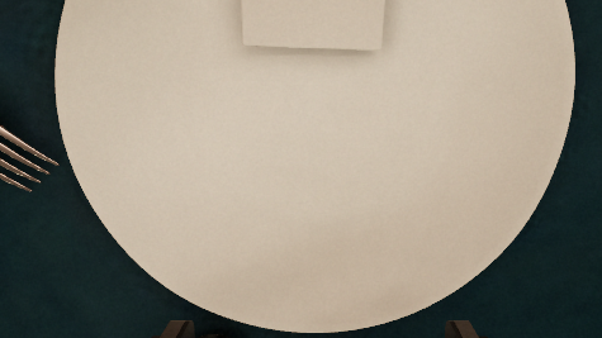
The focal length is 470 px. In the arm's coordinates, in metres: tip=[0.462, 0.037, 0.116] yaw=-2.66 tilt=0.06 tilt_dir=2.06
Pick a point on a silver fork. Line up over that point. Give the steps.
Silver fork: pixel (28, 147)
Where the gripper would land: (321, 261)
Offset right in the picture: about -0.128 m
Offset up in the picture: about 0.056 m
Picture right, in the arm's axes = (cos(yaw), sin(yaw)) = (cos(-2.66), sin(-2.66)) = (-0.886, -0.463)
Picture up, in the arm's axes = (-sin(yaw), cos(yaw)) = (0.463, -0.886)
Move = offset right * picture right + offset up * picture up = -0.128 * (-0.886, -0.463) + 0.056 * (0.463, -0.886) = (0.139, 0.010) m
Target = tip + move = (0.462, 0.037) + (0.139, 0.010) = (0.601, 0.047) m
Distance to move = sqrt(0.139^2 + 0.010^2) = 0.139 m
Lined up to begin with (within 0.02 m)? 0.139 >= 0.02, so no
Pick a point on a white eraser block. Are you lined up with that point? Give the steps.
White eraser block: pixel (323, 4)
Where the gripper would land: (321, 261)
Offset right in the picture: about 0.001 m
Offset up in the picture: about 0.114 m
Picture right, in the arm's axes = (cos(yaw), sin(yaw)) = (cos(-2.66), sin(-2.66)) = (-0.886, -0.463)
Picture up, in the arm's axes = (-sin(yaw), cos(yaw)) = (0.463, -0.886)
Move = offset right * picture right + offset up * picture up = 0.001 * (-0.886, -0.463) + 0.114 * (0.463, -0.886) = (0.052, -0.101) m
Target = tip + move = (0.462, 0.037) + (0.052, -0.101) = (0.514, -0.064) m
Distance to move = sqrt(0.052^2 + (-0.101)^2) = 0.114 m
Lined up (within 0.02 m)? 0.114 >= 0.02, so no
